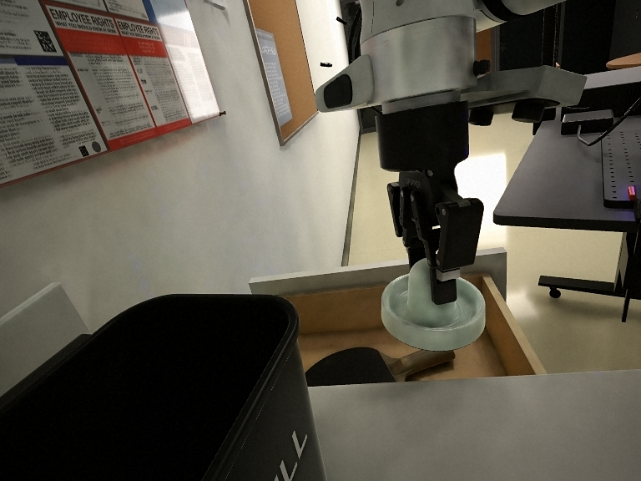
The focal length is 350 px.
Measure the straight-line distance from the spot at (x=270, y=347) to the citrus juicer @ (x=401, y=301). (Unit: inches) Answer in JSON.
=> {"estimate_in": 7.9}
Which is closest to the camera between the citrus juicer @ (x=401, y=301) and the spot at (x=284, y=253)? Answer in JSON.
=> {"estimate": "citrus juicer @ (x=401, y=301)"}
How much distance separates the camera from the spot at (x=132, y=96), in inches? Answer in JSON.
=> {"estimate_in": 17.7}
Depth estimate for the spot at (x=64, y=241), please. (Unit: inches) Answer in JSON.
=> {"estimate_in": 13.4}
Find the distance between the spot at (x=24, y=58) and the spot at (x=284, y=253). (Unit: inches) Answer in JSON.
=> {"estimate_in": 29.3}
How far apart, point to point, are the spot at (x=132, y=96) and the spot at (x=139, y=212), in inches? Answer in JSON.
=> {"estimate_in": 5.9}
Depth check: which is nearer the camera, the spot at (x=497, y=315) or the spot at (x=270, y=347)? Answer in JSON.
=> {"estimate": "spot at (x=270, y=347)"}
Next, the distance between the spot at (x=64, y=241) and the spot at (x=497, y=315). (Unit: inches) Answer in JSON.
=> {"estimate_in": 21.6}
